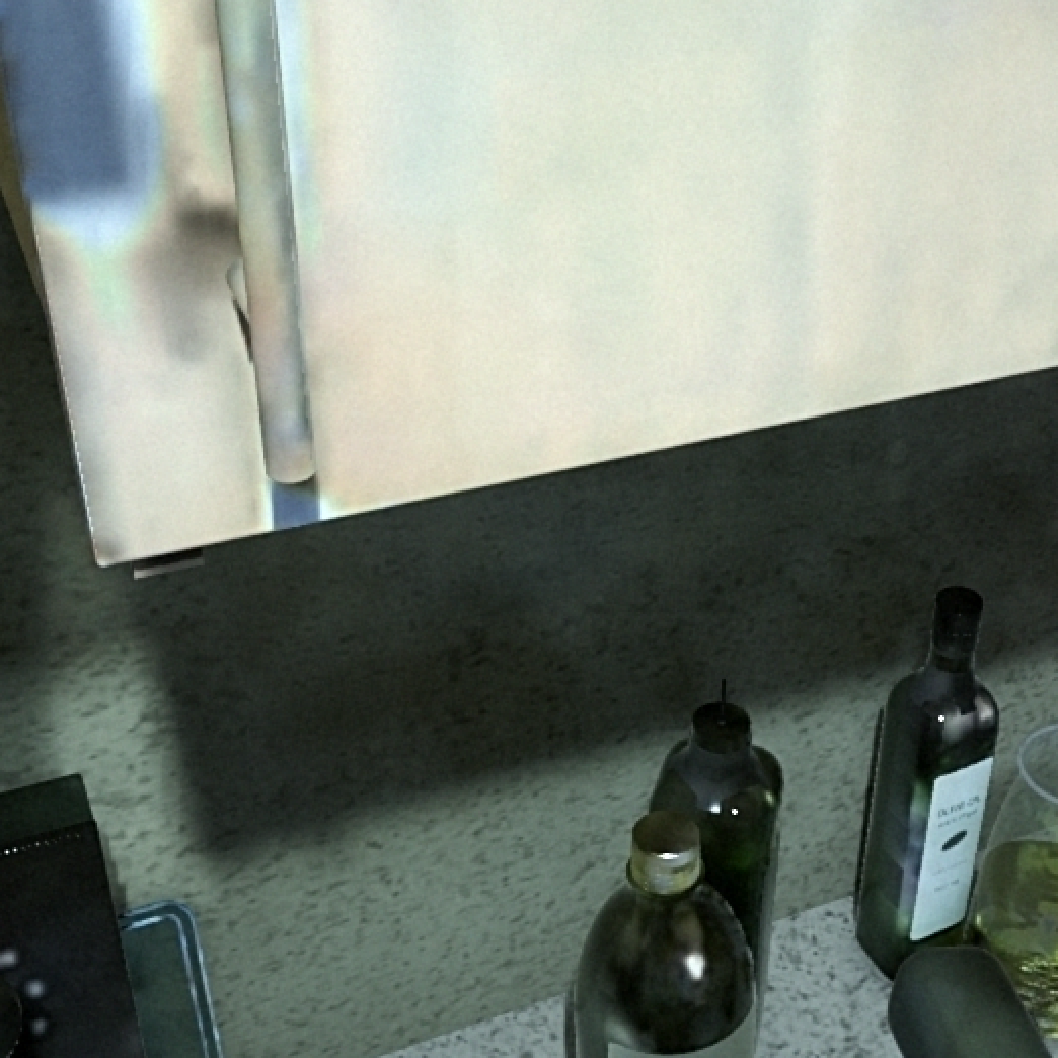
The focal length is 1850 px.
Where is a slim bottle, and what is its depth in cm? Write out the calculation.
Pixel: (923, 904)
Edges: (875, 777), (986, 792)
Size in the image = sqrt((986 - 875)^2 + (792 - 777)^2) = 112 px
Physical size: about 6.5 cm
Depth = focal length * physical size / size in the image = 1850 * 6.5 / 112 = 107.4 cm
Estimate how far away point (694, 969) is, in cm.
88.0
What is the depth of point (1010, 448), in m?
1.043
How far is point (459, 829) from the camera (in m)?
0.998
